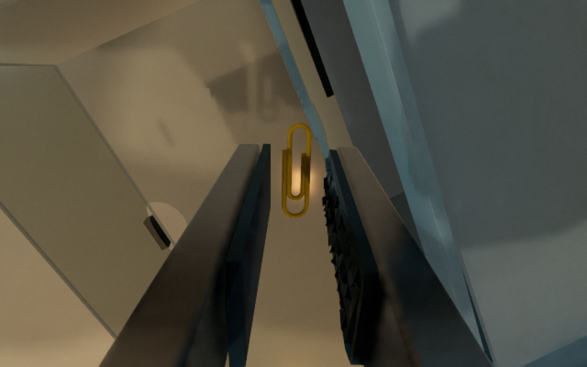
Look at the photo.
Input: length the yellow paper clip please
[centimeters] Round it. Number only.
Output: 3
Input: What's the distance from my viewpoint to the yellow paper clip in centimeters? Round it. Number only.
Output: 9
